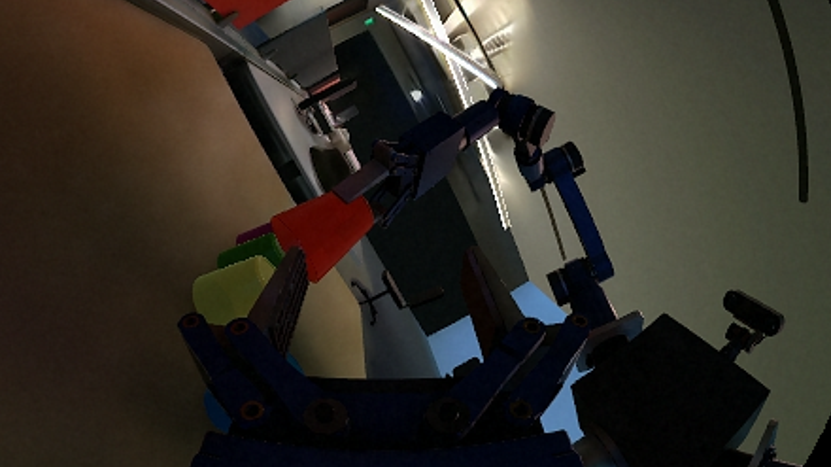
Q: How big a vertical shift, in the gripper frame, aims the gripper at the spot at x=518, y=123 in mm? Answer in JSON. Count up as positive.
A: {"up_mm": 20}
Q: So is the red plastic cup seen at x=327, y=218 left of the fingers, or right of them? Answer in JSON.
A: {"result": "left"}
Q: What translation of the gripper, in its own frame, lands the fingertips on the spot at x=503, y=114 in mm? Answer in JSON. Positive means right and up and forward.
A: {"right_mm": 182, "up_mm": 30, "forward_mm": 355}
Q: Does the spot at x=518, y=123 lie on the left-hand or right-hand side of the gripper? Answer in JSON.
A: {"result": "right"}
Q: I want to know the distance between the gripper fingertips and the spot at x=386, y=216. Give it in mm. Answer in JSON.
A: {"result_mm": 233}
Q: How far is the red plastic cup seen at x=327, y=218 beyond where the jaws currently end, along the gripper axis in mm? Answer in JSON.
A: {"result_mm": 135}
Q: How far is the spot at x=518, y=123 beyond where the jaws currently end, along the gripper axis in mm? Answer in JSON.
A: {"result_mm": 335}
